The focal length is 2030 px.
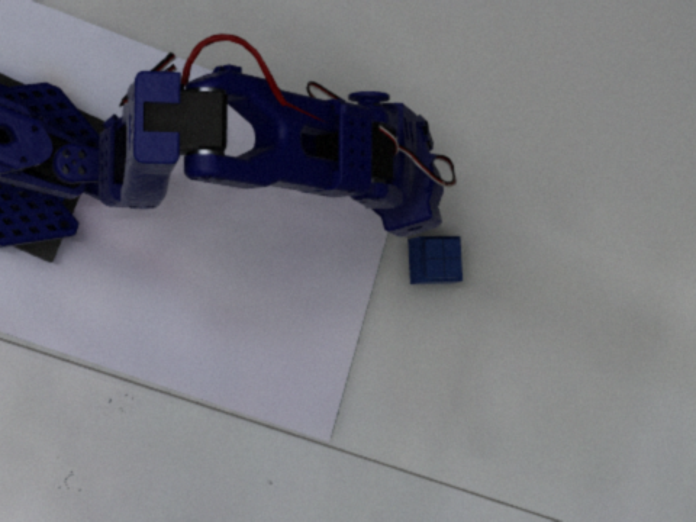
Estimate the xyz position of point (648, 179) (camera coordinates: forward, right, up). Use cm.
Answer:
(146.1, 21.7, 5.9)

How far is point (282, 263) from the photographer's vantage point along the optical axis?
1353 millimetres

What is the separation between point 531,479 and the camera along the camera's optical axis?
1406 mm

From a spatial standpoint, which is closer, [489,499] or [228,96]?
[228,96]

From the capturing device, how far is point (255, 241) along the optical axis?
4.423ft

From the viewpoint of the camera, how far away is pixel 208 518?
1322 millimetres

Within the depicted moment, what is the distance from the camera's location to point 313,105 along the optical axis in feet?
3.775

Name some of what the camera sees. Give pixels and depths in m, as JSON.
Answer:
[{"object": "blue block", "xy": [432, 268], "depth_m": 1.367}]

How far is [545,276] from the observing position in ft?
4.674

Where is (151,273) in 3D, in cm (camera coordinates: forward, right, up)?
(132.1, -12.8, -0.8)

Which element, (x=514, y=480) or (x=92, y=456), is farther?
(x=514, y=480)

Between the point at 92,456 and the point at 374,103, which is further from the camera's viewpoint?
the point at 92,456

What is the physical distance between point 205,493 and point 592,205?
1.147ft

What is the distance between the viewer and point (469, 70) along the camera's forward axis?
1.418 metres

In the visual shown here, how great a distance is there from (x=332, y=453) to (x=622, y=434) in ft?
0.718

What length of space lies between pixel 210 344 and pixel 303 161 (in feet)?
0.752

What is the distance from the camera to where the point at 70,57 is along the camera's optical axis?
1315 mm

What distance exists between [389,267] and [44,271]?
0.239m
